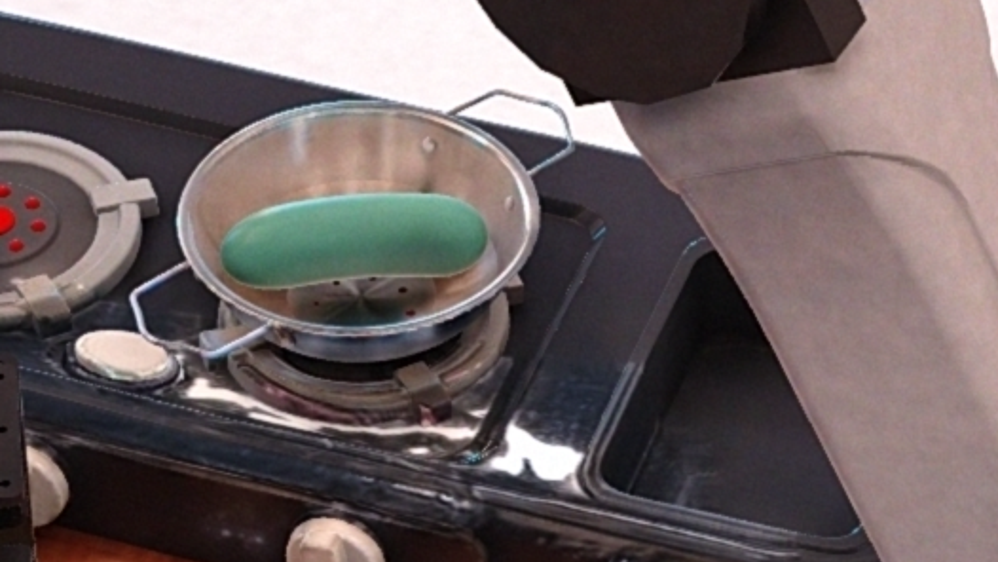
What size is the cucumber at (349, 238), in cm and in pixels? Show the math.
Actual span ≈ 7.3 cm
Edge pixels: (220, 248), (487, 228)
Span in pixels = √((487 - 220)² + (248 - 228)²) = 268 px
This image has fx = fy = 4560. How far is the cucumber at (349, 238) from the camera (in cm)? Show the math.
Distance = focal length × actual span / span in pixels = 4560 × 7.3 / 268 = 124.2 cm
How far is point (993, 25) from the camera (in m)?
2.623
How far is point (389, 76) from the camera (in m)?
2.573
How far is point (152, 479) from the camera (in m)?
1.225
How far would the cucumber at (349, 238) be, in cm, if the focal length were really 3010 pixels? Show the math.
Distance = focal length × actual span / span in pixels = 3010 × 7.3 / 268 = 82.0 cm
